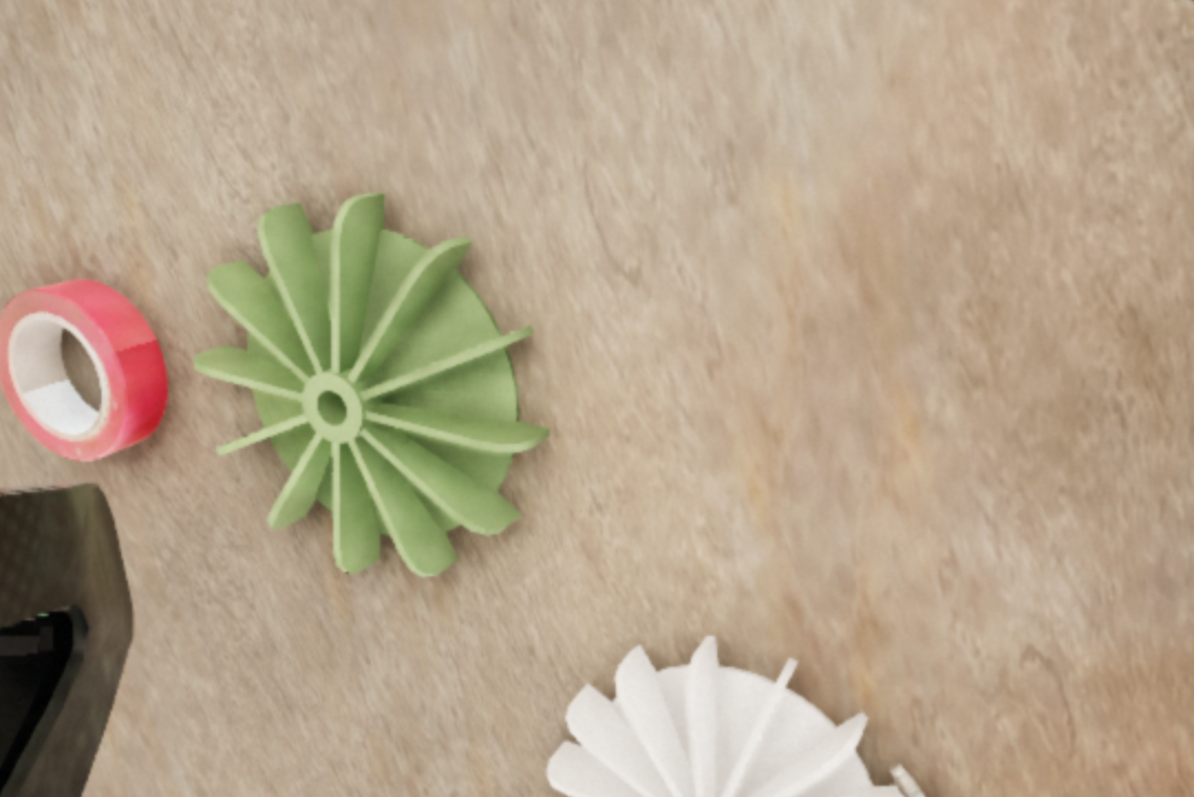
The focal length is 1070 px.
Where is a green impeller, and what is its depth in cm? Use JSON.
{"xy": [369, 402], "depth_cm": 29.3}
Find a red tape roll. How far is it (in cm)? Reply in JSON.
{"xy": [91, 319], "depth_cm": 32.4}
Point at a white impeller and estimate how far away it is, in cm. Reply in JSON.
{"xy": [680, 764], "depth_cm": 29.9}
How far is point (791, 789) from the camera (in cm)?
27.9
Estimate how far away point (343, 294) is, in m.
0.284
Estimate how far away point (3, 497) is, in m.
0.068
